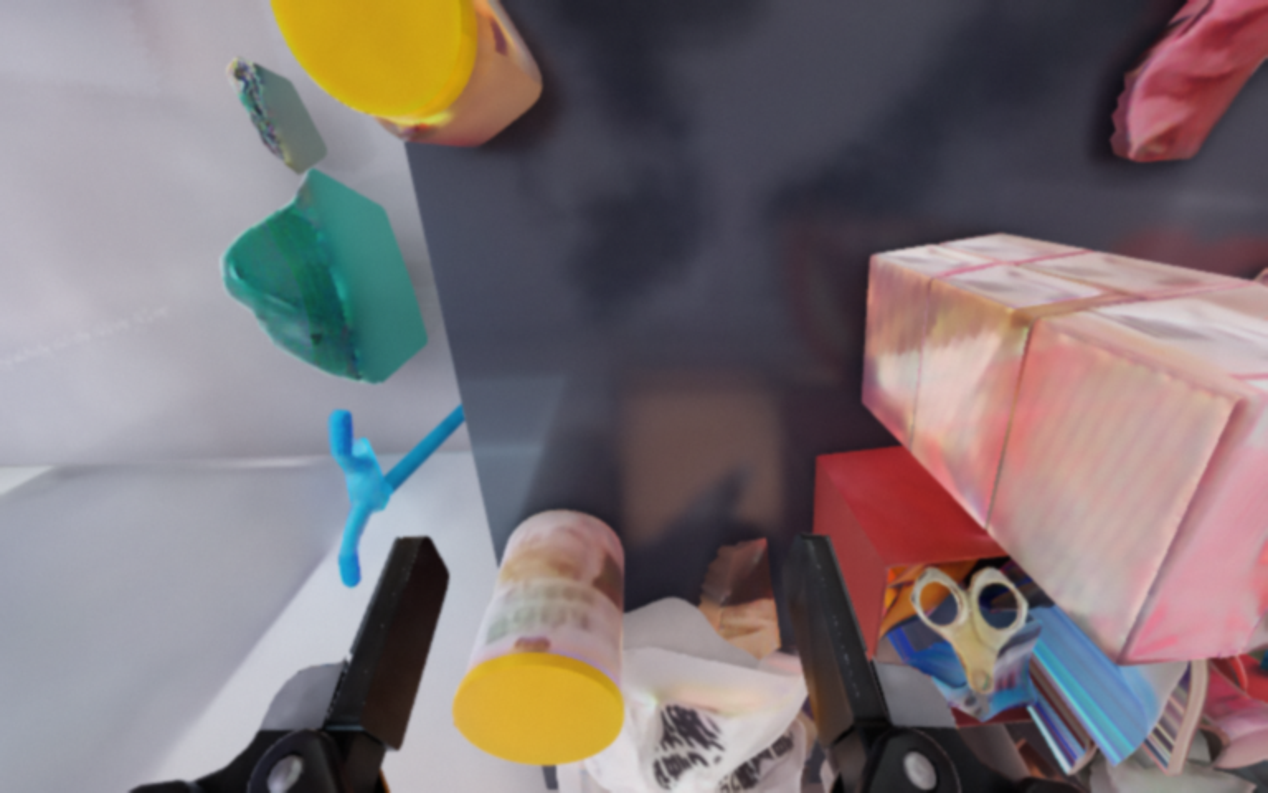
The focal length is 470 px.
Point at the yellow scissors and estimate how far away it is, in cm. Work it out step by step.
Pixel: (983, 646)
Edges: (951, 645), (1023, 597)
Size in the image = √((1023 − 951)² + (645 − 597)²) = 87 px
Actual size ≈ 4.7 cm
Depth = focal length × actual size ÷ size in the image = 470 × 4.7 ÷ 87 = 25.4 cm
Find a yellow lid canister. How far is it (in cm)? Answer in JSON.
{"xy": [535, 605], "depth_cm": 29.2}
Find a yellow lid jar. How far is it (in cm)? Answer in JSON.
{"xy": [492, 99], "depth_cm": 19.4}
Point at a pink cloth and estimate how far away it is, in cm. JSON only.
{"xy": [1215, 47], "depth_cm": 22.7}
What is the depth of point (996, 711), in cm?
28.1
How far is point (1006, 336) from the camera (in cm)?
18.5
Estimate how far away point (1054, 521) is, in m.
0.175
